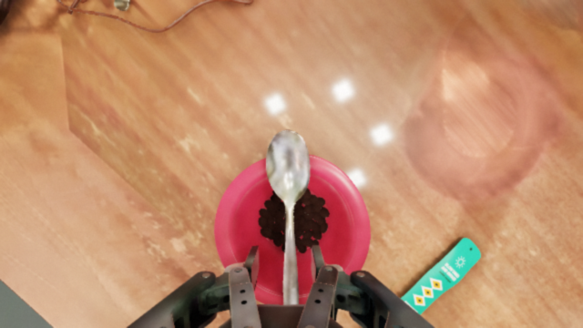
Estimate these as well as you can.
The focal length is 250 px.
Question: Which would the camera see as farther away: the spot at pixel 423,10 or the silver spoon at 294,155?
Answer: the spot at pixel 423,10

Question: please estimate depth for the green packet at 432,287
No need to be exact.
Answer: around 28 cm

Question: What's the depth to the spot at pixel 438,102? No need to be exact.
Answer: around 27 cm

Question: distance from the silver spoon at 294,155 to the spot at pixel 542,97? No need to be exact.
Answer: around 29 cm

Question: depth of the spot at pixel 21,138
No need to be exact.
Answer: around 28 cm

